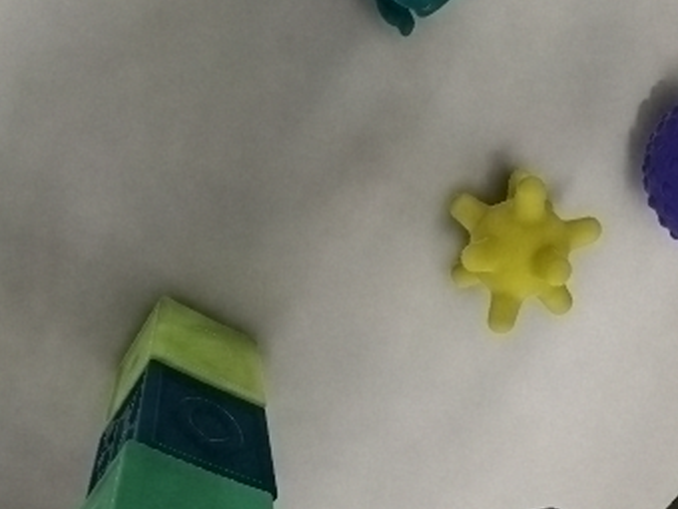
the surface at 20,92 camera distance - 21.0 centimeters.
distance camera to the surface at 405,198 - 26.7 centimeters.
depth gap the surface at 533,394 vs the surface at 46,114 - 12.4 centimeters.
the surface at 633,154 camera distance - 28.9 centimeters.
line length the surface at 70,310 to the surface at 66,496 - 14.0 centimeters.
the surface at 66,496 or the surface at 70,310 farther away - The surface at 66,496.
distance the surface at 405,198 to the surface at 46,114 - 17.1 centimeters.
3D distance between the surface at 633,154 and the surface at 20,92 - 32.0 centimeters.
